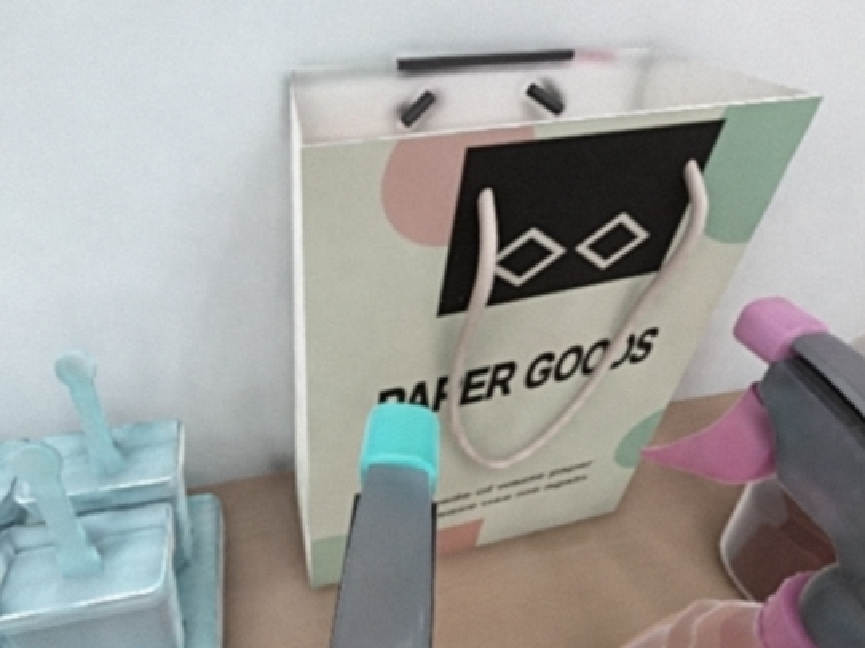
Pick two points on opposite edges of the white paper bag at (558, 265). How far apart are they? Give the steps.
Physical size ≈ 23.9 cm
Edge pixels: (556, 49), (562, 523)
Apparent size = √((562 - 556)² + (523 - 49)²) = 474 px
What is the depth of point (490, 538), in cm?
28.5
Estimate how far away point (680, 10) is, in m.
0.24
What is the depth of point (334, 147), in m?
0.12
